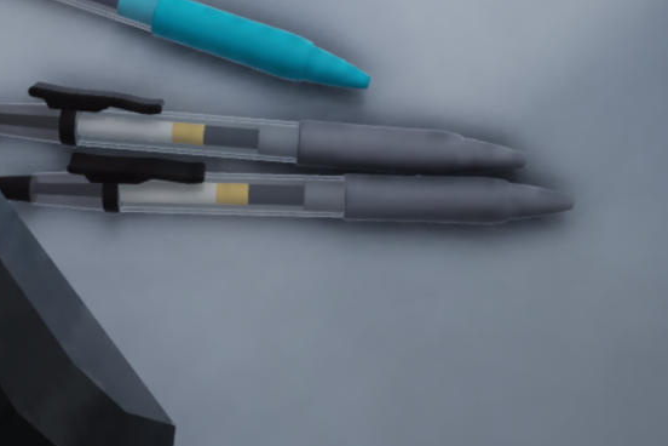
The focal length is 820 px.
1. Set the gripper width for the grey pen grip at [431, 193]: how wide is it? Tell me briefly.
The grey pen grip at [431, 193] measures 11 mm across.
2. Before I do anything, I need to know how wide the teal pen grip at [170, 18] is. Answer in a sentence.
The real width of the teal pen grip at [170, 18] is roughly 12 mm.
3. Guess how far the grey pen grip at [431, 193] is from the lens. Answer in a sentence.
Measured from the camera, the grey pen grip at [431, 193] is 201 mm away.
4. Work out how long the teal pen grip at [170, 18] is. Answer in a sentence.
The object referred to as the teal pen grip at [170, 18] is roughly 58 mm long.
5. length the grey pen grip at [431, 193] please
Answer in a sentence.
The span of the grey pen grip at [431, 193] along its longest direction is 58 mm.
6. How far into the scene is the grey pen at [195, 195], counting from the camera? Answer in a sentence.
From where the picture was taken, the grey pen at [195, 195] is about 202 mm away.
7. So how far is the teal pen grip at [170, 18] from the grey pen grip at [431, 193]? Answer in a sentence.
A straight line from the teal pen grip at [170, 18] to the grey pen grip at [431, 193] would be 79 mm long.
